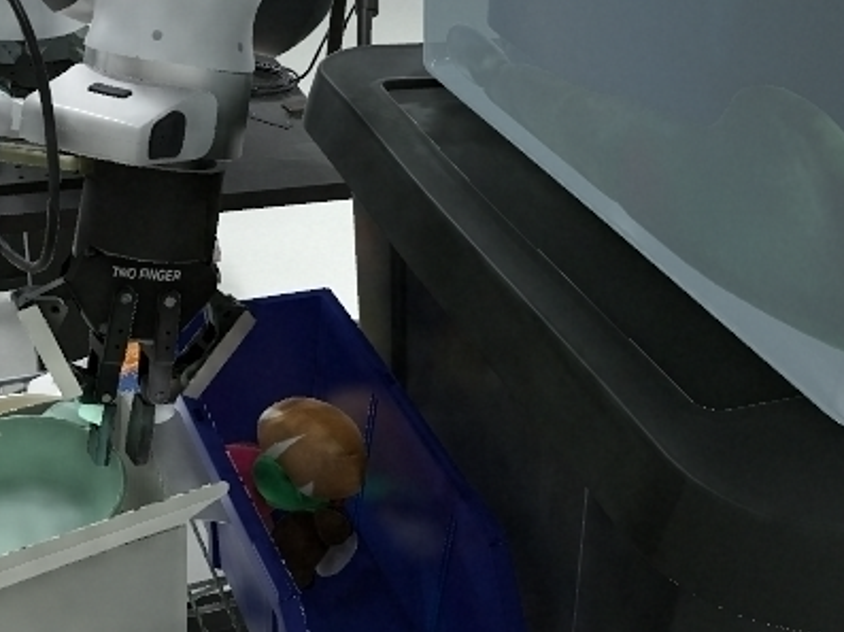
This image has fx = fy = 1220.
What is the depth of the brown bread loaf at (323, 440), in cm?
80.8
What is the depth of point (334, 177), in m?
1.27
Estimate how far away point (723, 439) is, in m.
0.48
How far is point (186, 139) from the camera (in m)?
0.60
